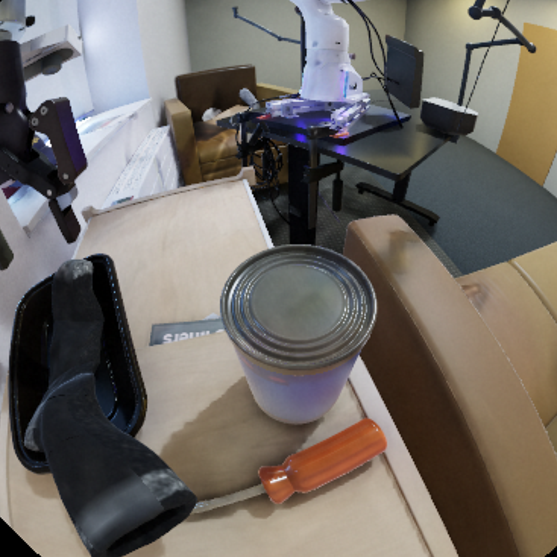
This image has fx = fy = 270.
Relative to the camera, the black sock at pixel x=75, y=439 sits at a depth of 9.3 centimetres.
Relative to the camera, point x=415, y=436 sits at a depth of 29.5 centimetres.
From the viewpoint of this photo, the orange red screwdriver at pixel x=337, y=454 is 14.4 centimetres away.
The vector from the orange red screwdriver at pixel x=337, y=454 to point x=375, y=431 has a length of 3.0 centimetres.
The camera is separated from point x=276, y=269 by 14.2 centimetres.
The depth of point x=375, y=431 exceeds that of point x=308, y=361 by 4.5 centimetres.
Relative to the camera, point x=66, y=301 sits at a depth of 22.5 centimetres.
